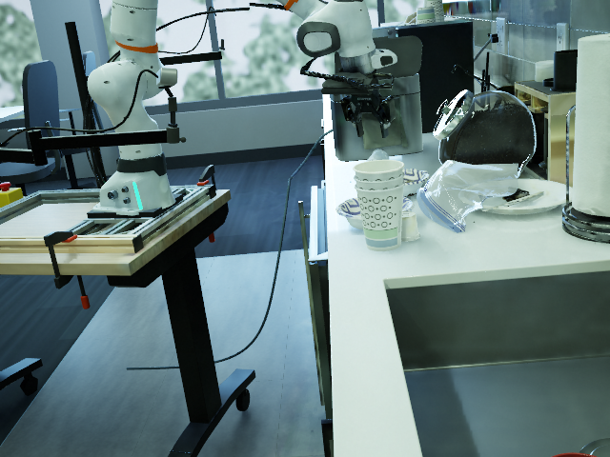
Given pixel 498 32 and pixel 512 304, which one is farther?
pixel 498 32

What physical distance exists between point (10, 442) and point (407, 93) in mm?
1715

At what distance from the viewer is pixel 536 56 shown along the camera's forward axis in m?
1.93

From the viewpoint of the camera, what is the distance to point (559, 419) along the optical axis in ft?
3.20

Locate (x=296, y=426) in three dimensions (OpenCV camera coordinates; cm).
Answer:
(-2.6, 63.7, 221.6)

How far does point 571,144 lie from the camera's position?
1423 mm

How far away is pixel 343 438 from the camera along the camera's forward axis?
27.68 inches

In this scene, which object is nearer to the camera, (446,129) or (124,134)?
(124,134)

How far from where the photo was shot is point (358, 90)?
158.5 cm

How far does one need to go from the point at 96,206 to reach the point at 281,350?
1.10 meters

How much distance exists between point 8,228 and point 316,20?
108.7 cm

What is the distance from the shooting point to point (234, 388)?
2184mm

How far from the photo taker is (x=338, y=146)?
75.18 inches

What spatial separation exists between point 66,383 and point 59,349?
32.1cm

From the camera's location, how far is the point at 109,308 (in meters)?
3.29

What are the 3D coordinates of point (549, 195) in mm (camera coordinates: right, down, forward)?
(503, -68, 1415)

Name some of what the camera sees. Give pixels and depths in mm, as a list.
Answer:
- clear zip bag (449, 188): 1317 mm
- coffee bean jar (496, 134): 1516 mm
- paper towel holder (575, 213): 1204 mm

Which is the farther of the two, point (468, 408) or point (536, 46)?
point (536, 46)
